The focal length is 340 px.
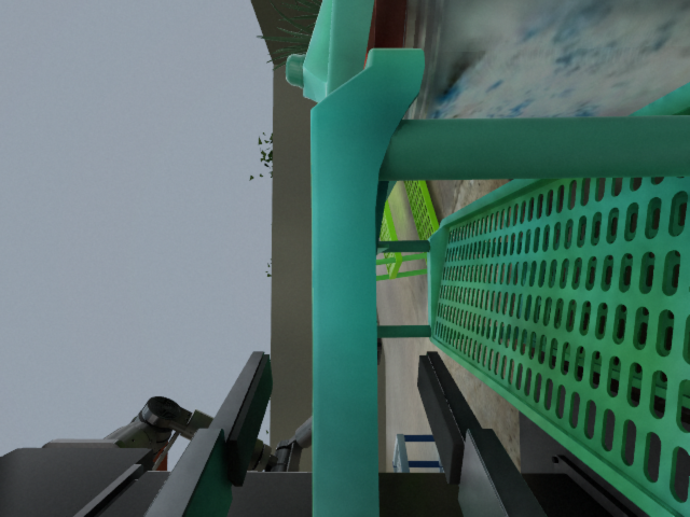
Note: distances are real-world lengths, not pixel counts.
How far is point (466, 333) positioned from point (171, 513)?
47.4 cm

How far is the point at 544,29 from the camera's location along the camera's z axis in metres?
0.319

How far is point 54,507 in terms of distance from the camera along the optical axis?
466mm

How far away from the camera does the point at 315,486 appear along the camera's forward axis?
0.388 feet

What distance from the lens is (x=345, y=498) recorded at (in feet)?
0.386

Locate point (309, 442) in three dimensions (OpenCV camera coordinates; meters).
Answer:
(-0.098, 0.513, 0.941)

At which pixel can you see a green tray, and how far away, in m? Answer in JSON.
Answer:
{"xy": [343, 165], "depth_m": 0.122}

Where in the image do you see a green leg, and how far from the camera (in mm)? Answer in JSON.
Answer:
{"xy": [424, 332], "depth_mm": 642}

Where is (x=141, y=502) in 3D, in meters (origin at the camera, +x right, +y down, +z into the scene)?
(-0.290, 0.349, 0.481)

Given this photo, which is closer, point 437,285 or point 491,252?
point 491,252

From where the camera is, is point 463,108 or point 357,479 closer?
point 357,479

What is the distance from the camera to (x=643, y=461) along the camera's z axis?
19.3 cm

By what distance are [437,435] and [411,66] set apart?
135 millimetres

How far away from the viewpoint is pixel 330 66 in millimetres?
212

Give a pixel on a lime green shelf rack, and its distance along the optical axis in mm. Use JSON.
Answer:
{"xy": [428, 204], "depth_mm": 1399}

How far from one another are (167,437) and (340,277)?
3.282 ft

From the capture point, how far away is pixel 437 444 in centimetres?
10.3

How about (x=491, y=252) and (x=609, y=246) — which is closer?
(x=609, y=246)

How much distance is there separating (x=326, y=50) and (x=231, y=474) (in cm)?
28.2

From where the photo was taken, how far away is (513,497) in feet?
0.226
